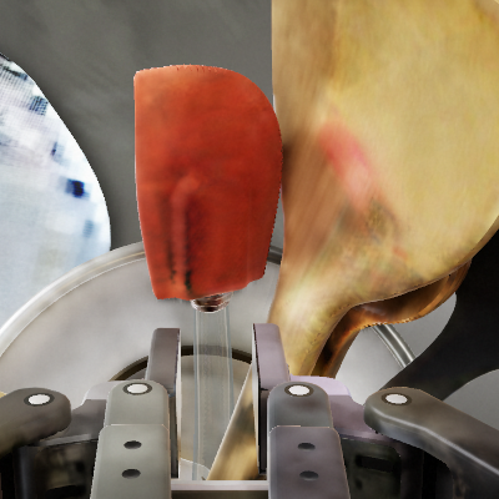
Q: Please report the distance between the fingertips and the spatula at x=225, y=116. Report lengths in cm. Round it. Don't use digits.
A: Six centimetres.
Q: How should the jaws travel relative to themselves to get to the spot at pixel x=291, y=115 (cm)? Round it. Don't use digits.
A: Two centimetres right, then six centimetres up, then two centimetres forward.
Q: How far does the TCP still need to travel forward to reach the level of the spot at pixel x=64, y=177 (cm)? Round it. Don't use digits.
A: Twenty-one centimetres.
